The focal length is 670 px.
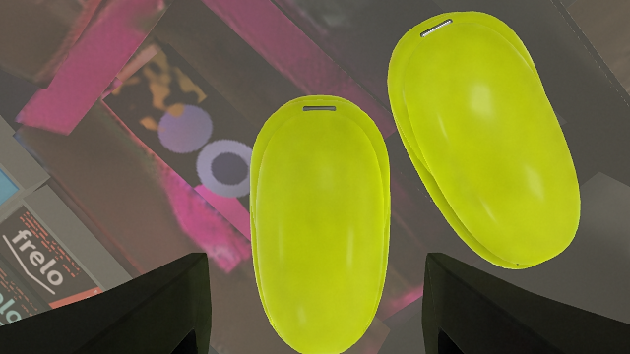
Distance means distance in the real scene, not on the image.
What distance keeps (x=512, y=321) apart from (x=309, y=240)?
0.214 feet

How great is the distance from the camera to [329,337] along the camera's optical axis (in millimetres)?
138

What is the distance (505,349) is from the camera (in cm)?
7.2

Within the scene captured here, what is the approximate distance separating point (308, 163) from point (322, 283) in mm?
24

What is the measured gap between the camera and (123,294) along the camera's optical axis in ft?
0.27

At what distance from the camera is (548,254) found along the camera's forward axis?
0.445 feet

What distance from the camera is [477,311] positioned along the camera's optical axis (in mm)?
82

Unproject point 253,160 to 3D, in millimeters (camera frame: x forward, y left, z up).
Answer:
(141, 13, 3)

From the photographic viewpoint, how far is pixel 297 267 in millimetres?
133

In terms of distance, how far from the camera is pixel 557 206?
0.429ft

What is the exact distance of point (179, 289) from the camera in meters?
0.09

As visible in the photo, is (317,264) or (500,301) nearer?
(500,301)

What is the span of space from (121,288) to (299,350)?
2.57 inches

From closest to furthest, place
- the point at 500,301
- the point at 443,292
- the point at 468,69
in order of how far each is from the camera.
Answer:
the point at 500,301, the point at 443,292, the point at 468,69

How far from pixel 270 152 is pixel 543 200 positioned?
5.4cm

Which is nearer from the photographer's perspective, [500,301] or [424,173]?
[500,301]

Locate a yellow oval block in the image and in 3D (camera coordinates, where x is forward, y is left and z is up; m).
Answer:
(308, 232), at (0.132, 0.001, -0.011)

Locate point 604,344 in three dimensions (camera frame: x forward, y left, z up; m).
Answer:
(0.061, -0.026, -0.015)
